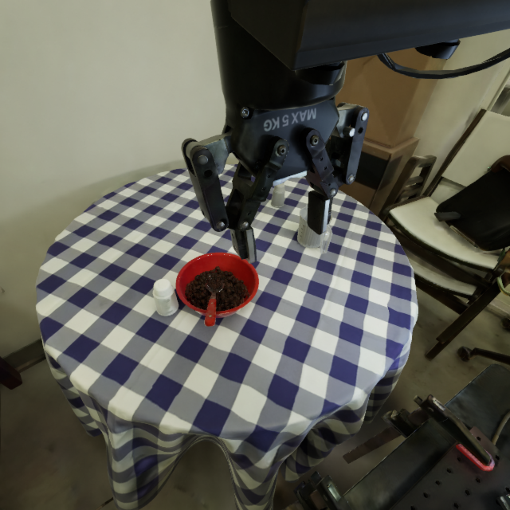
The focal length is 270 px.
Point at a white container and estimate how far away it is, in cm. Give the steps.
Position in the image: (161, 291)
Opposite edges: (154, 299), (175, 294)
Apparent span = sqrt((175 - 154)**2 + (299 - 294)**2) = 22 px
Physical span ~ 3.9 cm
Distance from the camera = focal length * physical span / apparent span = 270 * 3.9 / 22 = 47.9 cm
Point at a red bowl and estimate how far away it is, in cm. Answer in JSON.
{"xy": [231, 263], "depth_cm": 60.1}
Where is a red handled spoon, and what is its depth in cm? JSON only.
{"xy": [212, 305], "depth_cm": 47.8}
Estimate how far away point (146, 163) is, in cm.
106.3
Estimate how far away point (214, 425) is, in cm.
40.0
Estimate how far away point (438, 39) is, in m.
0.089
